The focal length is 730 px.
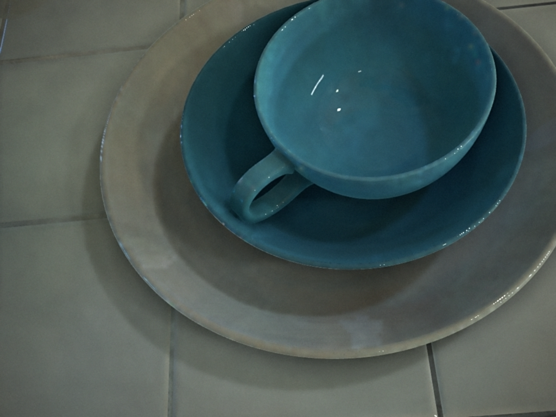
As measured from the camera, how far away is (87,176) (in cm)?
37.6

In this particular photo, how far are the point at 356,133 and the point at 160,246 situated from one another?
108 millimetres

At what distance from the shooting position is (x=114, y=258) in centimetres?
34.9

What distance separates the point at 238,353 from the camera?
1.043 feet

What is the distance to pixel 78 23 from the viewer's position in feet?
1.430

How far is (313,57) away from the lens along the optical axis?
0.347 meters

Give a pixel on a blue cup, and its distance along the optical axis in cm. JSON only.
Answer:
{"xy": [412, 77], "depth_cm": 35.1}

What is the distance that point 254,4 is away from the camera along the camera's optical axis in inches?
15.39

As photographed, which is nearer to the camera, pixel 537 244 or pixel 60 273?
pixel 537 244

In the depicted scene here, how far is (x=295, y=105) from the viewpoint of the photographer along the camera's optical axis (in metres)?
0.345

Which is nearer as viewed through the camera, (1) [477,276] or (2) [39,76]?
(1) [477,276]

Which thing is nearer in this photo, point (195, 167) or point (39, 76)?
point (195, 167)

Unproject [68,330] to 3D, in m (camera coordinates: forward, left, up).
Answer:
(0.332, 0.095, -0.055)

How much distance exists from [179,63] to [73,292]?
12.8 cm

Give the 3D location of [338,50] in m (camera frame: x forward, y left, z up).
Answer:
(0.351, -0.029, 0.076)

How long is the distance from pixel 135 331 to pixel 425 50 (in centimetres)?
18.6

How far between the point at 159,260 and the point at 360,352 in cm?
9.6

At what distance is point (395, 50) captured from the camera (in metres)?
0.349
